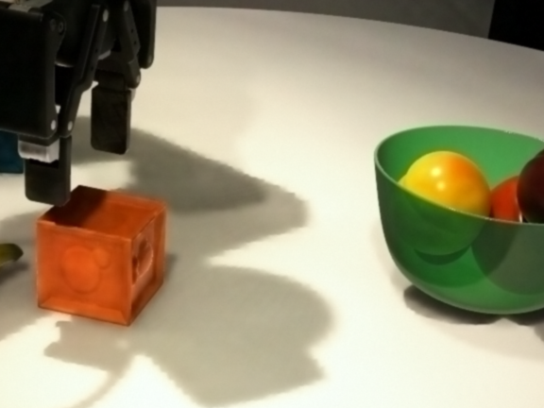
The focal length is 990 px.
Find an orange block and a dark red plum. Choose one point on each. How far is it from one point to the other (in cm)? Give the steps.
Orange block: pixel (110, 274), depth ≈ 52.8 cm
Dark red plum: pixel (541, 194), depth ≈ 53.0 cm
Difference in the image plane ≈ 23.6 cm
Depth difference = 53.0 − 52.8 = 0.2 cm
Straight-line distance = √(difference in the image plane² + depth difference²) = √(23.6² + 0.2²) = 23.6 cm
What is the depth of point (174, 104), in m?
0.88
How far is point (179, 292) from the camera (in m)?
0.58
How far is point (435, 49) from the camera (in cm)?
117.4
